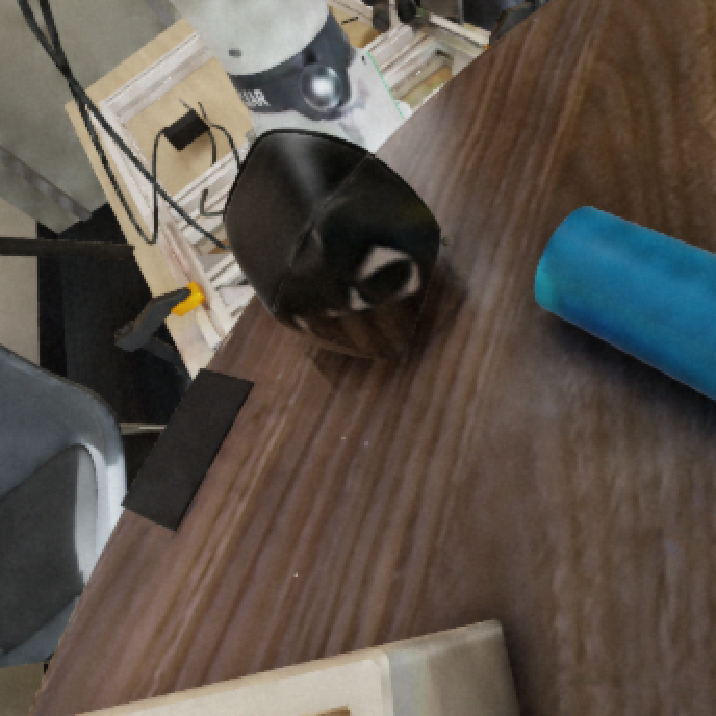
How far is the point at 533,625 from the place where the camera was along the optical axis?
0.304ft

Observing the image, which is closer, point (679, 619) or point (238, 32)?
point (679, 619)

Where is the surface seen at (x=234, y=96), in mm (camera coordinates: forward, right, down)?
(883, -183, -457)

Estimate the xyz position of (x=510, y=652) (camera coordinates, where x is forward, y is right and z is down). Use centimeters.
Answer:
(9.3, 3.6, 6.6)

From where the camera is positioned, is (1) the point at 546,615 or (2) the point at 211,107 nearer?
(1) the point at 546,615

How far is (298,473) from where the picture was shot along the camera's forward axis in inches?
5.63

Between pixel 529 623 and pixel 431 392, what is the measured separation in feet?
0.213

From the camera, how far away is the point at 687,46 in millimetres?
144

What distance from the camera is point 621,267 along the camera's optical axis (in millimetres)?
89

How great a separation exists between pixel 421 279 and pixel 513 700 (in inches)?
4.05

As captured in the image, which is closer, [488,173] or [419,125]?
[488,173]

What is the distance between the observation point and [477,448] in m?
0.118

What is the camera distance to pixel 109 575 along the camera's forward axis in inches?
6.32

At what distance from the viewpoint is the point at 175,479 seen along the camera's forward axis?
0.538ft

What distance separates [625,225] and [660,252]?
12 mm

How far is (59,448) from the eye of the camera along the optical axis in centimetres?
141.3

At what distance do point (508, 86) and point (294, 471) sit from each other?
0.173 meters
